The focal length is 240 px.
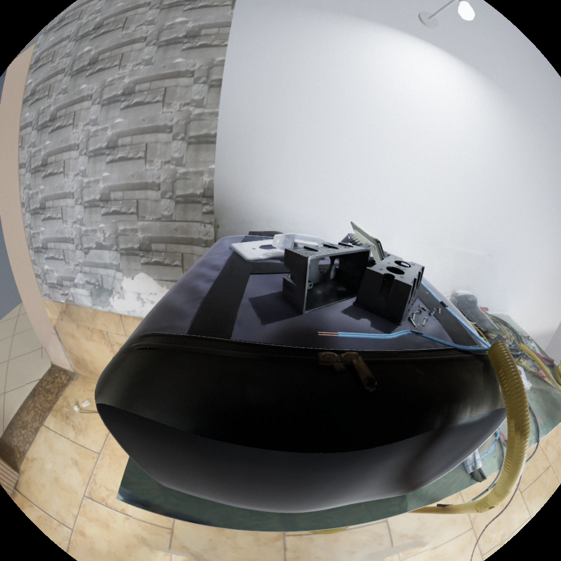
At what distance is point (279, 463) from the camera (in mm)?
149

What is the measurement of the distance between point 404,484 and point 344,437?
25.4 cm

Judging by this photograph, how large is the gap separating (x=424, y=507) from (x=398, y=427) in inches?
25.55

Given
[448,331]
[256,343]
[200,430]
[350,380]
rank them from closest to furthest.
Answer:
[200,430] < [350,380] < [256,343] < [448,331]

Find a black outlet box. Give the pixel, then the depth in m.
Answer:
(384,297), 0.243 m

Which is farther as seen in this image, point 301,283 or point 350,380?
point 301,283

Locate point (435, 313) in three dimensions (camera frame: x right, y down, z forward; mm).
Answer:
(199, 42, 260)

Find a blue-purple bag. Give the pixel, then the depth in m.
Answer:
(195,375), 0.166 m

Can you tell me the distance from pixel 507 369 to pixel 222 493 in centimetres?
34.9

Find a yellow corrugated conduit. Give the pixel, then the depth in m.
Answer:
(516, 396), 0.116 m

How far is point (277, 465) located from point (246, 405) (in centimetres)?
6.1

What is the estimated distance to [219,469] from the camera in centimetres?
16.6

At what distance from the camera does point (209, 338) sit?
0.192 metres

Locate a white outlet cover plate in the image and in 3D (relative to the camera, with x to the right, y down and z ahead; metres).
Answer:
(247,251), at (-0.054, -0.047, 0.383)

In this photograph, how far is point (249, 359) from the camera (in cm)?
18.1

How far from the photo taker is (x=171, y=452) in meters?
0.167

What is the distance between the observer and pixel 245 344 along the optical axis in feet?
0.629

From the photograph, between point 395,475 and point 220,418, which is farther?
point 395,475

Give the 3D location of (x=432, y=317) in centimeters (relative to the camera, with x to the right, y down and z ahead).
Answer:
(18.8, 4.6, 25.1)

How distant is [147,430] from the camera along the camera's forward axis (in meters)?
0.157

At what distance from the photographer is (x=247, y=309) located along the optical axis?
0.240 m
